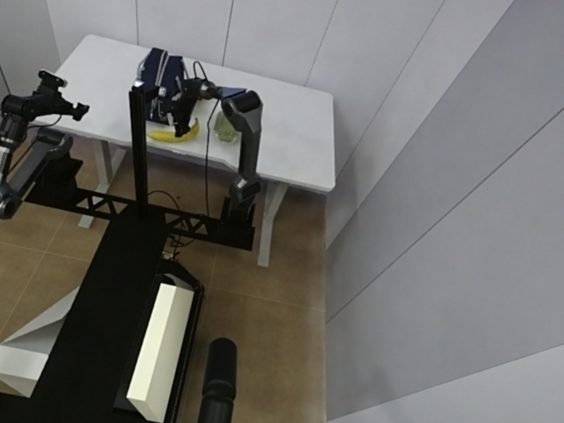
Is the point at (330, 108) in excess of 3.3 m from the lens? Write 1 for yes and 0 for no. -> 0
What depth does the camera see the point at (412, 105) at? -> 1.49 m
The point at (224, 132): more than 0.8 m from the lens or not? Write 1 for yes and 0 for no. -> 1
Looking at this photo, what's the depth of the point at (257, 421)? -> 1.63 m
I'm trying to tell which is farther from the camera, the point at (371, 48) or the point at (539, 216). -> the point at (371, 48)
